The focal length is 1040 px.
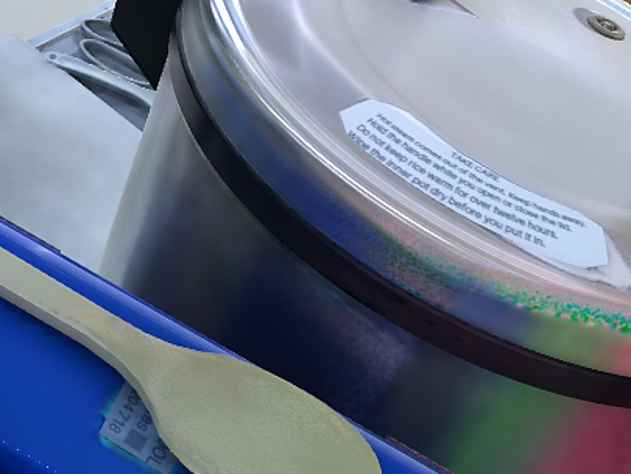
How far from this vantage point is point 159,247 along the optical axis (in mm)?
519

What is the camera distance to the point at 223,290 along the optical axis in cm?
48.1

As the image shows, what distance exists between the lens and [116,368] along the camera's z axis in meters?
0.369

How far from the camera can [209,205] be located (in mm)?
476

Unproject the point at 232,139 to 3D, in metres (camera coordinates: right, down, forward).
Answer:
(-0.036, -0.042, 0.454)

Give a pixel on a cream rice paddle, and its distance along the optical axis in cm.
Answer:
(204, 398), 37.4 cm

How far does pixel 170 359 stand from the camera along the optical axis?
37.7cm

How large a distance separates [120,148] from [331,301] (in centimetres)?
51.8

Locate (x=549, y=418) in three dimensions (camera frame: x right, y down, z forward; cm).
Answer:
(10.0, 7.7, 44.6)

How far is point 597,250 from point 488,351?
0.208 feet

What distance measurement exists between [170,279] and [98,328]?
0.460 feet

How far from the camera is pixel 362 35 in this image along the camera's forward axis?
0.502 metres

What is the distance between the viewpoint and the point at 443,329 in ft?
1.386

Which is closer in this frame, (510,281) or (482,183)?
(510,281)

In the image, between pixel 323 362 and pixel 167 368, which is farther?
pixel 323 362

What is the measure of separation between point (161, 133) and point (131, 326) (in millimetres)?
165

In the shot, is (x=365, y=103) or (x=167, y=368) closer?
(x=167, y=368)

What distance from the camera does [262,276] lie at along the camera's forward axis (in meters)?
0.460
